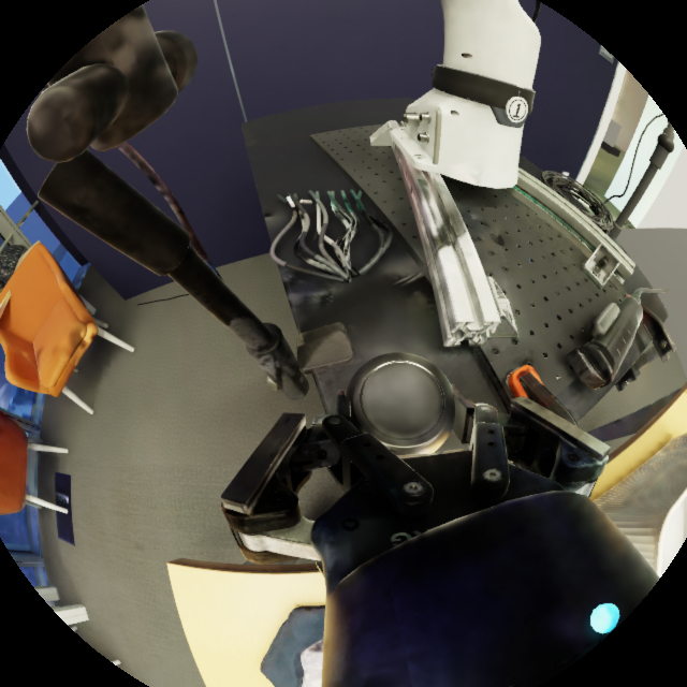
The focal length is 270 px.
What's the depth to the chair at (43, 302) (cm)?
Its depth is about 84.4cm.

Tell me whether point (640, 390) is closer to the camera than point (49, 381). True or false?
False.

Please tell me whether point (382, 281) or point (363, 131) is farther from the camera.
Farther: point (363, 131)

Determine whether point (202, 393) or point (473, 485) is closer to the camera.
That's point (473, 485).

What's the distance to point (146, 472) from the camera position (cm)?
Approximately 92.4cm.

